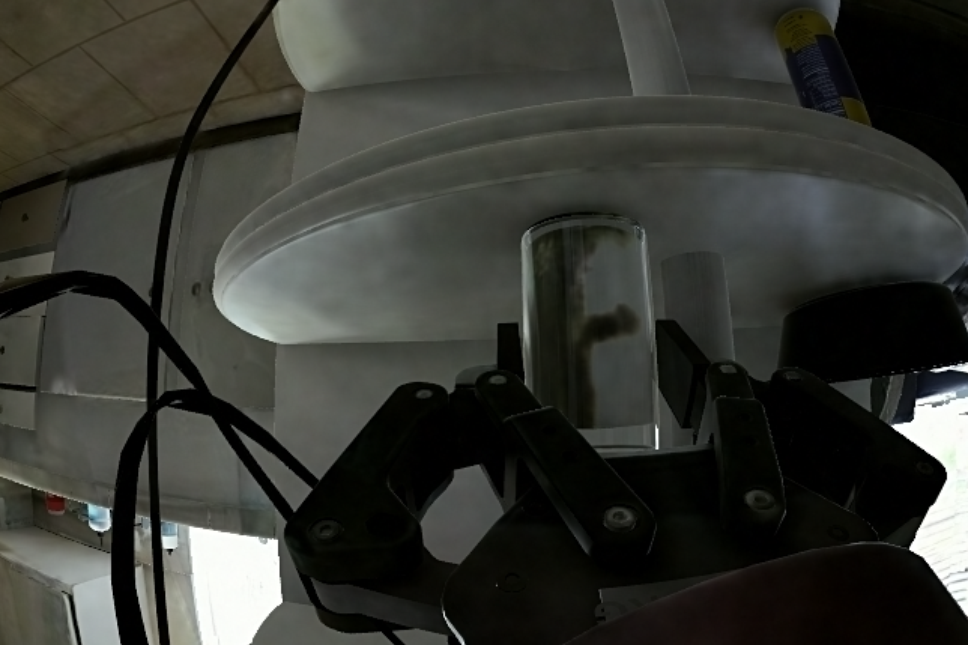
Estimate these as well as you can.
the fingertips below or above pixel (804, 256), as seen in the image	below
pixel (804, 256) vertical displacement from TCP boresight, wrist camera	up by 2.8 centimeters
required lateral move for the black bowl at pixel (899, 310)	right
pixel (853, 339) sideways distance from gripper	right by 18.0 centimeters
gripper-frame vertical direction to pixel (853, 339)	down
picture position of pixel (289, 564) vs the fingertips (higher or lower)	lower
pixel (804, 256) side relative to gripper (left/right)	right
